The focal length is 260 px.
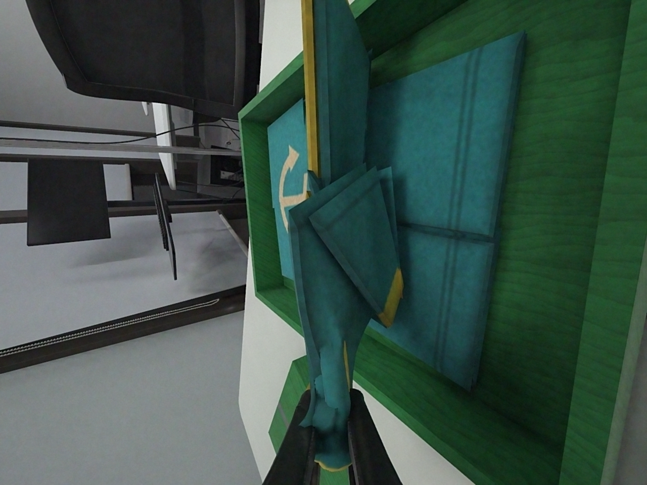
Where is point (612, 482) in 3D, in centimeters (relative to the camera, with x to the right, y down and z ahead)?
(10.7, 8.9, 9.6)

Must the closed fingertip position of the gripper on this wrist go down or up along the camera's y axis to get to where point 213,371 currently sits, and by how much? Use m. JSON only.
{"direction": "down", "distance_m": 0.529}

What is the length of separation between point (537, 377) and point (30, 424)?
147.5 cm

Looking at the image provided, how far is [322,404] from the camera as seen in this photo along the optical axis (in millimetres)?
74

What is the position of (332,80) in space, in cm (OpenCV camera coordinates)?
(0.3, -6.0, 9.7)

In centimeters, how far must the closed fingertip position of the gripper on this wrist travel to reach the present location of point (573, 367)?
9.5

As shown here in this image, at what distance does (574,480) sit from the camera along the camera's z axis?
0.076 metres

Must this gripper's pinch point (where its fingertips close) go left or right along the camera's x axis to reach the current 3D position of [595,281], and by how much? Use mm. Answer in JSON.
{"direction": "right", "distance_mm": 67}

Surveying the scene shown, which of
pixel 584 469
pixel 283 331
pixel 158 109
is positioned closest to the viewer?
pixel 584 469

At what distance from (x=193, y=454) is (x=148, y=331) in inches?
25.46

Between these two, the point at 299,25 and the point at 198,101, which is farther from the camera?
the point at 198,101

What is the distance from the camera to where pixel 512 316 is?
0.115 metres

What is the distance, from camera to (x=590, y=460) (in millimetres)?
73

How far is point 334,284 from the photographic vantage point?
92mm

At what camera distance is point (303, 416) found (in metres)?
0.074

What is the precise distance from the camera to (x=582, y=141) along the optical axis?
90mm

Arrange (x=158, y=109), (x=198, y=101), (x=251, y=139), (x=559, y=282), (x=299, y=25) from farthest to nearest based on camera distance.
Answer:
1. (x=158, y=109)
2. (x=198, y=101)
3. (x=251, y=139)
4. (x=299, y=25)
5. (x=559, y=282)

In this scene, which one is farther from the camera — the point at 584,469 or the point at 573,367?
the point at 573,367

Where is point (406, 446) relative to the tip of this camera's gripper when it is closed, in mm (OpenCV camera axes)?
(57, 93, 99)

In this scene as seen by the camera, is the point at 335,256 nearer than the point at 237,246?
Yes

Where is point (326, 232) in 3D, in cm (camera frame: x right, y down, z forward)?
(0.1, -0.3, 8.2)

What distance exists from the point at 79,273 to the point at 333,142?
1892mm

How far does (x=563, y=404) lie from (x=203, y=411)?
4.045 feet

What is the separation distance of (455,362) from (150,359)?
1428mm

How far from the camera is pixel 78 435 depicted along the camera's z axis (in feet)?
2.936

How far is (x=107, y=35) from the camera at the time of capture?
770 millimetres
